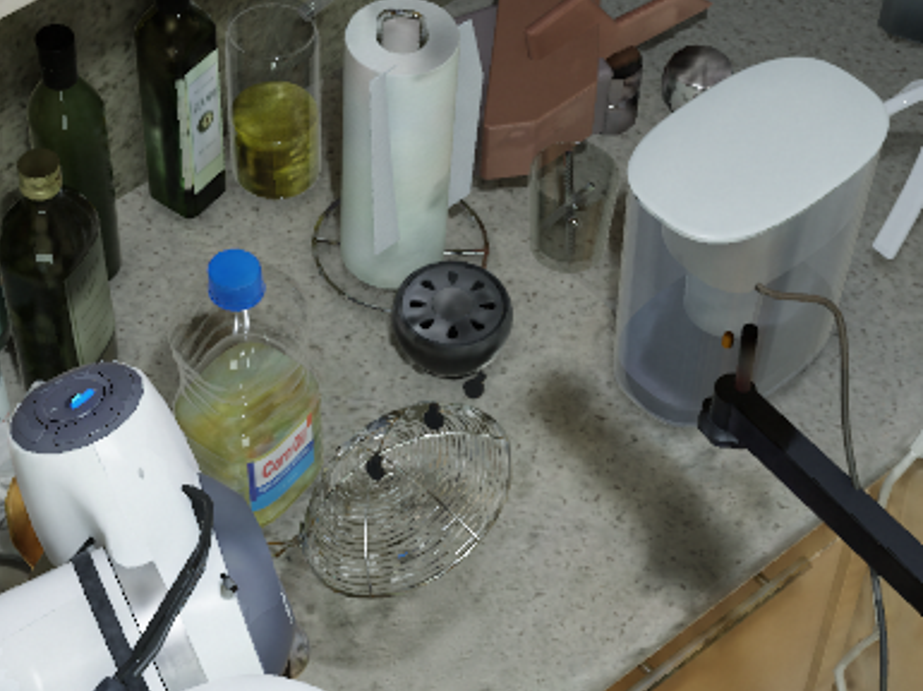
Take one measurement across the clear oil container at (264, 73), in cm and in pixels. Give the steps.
Physical size ≈ 7.7 cm
Edges: (227, 88), (318, 95)
Size in the image = √((318 − 227)² + (95 − 88)²) = 91 px
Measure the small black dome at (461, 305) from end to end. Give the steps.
Physical size ≈ 9.9 cm
Edges: (410, 358), (493, 274)
Size in the image = √((493 − 410)² + (358 − 274)²) = 118 px
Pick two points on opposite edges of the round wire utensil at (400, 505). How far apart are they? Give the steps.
Physical size ≈ 15.0 cm
Edges: (336, 592), (473, 408)
Size in the image = √((473 − 336)² + (592 − 408)²) = 229 px
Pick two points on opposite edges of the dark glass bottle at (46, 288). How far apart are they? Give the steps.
Physical size ≈ 8.6 cm
Edges: (4, 297), (107, 276)
Size in the image = √((107 − 4)² + (297 − 276)²) = 105 px
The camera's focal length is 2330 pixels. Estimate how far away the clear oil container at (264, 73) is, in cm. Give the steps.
Distance from the camera = focal length × physical size ÷ size in the image = 2330 × 7.7 ÷ 91 = 197.2 cm
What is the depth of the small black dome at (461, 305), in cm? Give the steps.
Distance from the camera = focal length × physical size ÷ size in the image = 2330 × 9.9 ÷ 118 = 195.5 cm
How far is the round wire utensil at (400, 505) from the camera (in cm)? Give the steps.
Distance from the camera = focal length × physical size ÷ size in the image = 2330 × 15.0 ÷ 229 = 152.6 cm
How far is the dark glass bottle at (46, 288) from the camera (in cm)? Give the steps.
Distance from the camera = focal length × physical size ÷ size in the image = 2330 × 8.6 ÷ 105 = 190.8 cm
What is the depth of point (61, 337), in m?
1.825
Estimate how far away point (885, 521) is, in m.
1.207
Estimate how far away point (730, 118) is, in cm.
174.5
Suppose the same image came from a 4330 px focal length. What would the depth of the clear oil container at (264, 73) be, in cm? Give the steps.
Distance from the camera = focal length × physical size ÷ size in the image = 4330 × 7.7 ÷ 91 = 366.4 cm
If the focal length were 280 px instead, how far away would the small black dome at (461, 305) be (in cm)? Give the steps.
Distance from the camera = focal length × physical size ÷ size in the image = 280 × 9.9 ÷ 118 = 23.5 cm
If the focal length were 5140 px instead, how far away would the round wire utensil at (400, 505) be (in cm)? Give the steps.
Distance from the camera = focal length × physical size ÷ size in the image = 5140 × 15.0 ÷ 229 = 336.7 cm
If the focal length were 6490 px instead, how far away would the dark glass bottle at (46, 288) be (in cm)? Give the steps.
Distance from the camera = focal length × physical size ÷ size in the image = 6490 × 8.6 ÷ 105 = 531.6 cm
